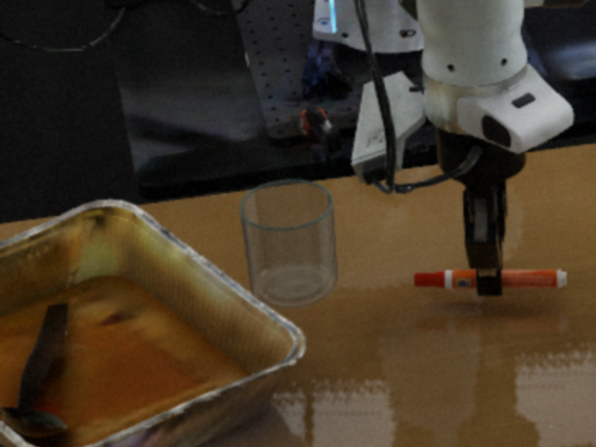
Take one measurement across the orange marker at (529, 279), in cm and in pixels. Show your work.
Real size ≈ 5.5 cm
Edge pixels: (503, 279), (566, 279)
Size in the image = 566 − 503 = 63 px
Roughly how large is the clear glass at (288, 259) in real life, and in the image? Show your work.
Real size ≈ 11.7 cm
Edge pixels: (284, 180), (292, 309)
Size in the image = √((292 − 284)² + (309 − 180)²) = 129 px
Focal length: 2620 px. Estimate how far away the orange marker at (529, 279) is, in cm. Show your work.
Depth = focal length × real size ÷ size in the image = 2620 × 5.5 ÷ 63 = 228.7 cm
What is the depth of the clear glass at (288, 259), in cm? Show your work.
Depth = focal length × real size ÷ size in the image = 2620 × 11.7 ÷ 129 = 237.6 cm
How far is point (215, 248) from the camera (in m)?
2.408
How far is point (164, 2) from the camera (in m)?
3.013
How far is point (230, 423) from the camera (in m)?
2.153
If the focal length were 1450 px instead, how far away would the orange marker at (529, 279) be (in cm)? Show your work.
Depth = focal length × real size ÷ size in the image = 1450 × 5.5 ÷ 63 = 126.6 cm
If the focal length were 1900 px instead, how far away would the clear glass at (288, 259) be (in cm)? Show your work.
Depth = focal length × real size ÷ size in the image = 1900 × 11.7 ÷ 129 = 172.3 cm
